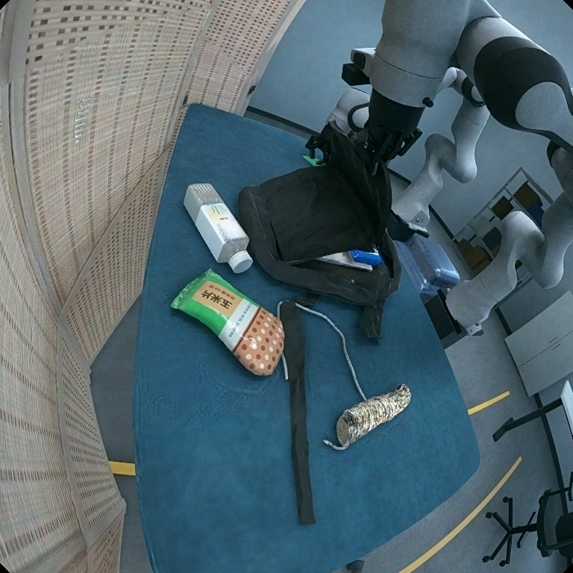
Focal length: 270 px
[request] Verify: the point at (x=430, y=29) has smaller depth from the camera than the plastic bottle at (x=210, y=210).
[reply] Yep.
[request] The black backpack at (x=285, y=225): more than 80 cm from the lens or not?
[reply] Nope.
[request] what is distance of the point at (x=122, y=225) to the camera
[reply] About 66.3 cm.
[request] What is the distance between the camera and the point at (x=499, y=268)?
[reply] About 63.2 cm.
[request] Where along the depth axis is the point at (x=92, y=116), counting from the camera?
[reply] About 32.7 cm.
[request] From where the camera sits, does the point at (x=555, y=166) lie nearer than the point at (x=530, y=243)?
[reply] Yep.
